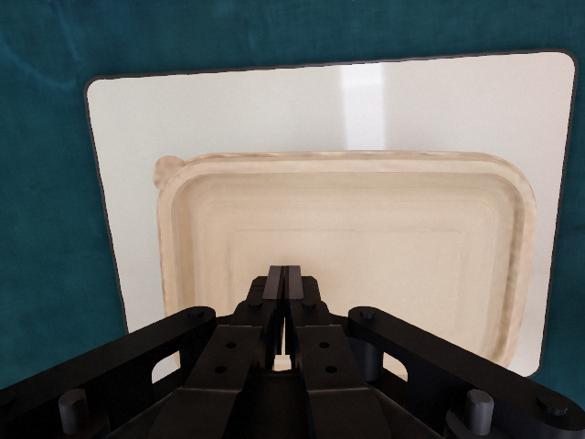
Depth estimate for the spot at pixel <224, 80>, please. (in metres) Format: JSON
Answer:
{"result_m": 0.203}
closer to camera: the spot at pixel <290, 287> or the spot at pixel <204, 88>? Format: JSON
Answer:
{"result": "spot at pixel <290, 287>"}
At what distance from the camera does the spot at pixel <512, 403> appear, in metres? Format: JSON
Answer:
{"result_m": 0.069}
Along the viewing direction, how far away is the spot at pixel <25, 417>, in metres? Format: JSON
Answer:
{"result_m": 0.067}
How far is the spot at pixel <224, 80> located from the spot at pixel <290, 287>, in metres? Format: JSON
Answer:
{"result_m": 0.139}
depth from camera for the spot at pixel <307, 363>
(in metres) Format: JSON
Answer:
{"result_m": 0.074}
Any idea how far the spot at pixel <204, 88> is from the spot at pixel <307, 363>, in metres? Format: JSON
Answer:
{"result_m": 0.180}
How far is the spot at pixel <76, 358> from me, looking through this camera, in metres? Format: JSON
Answer:
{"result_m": 0.084}
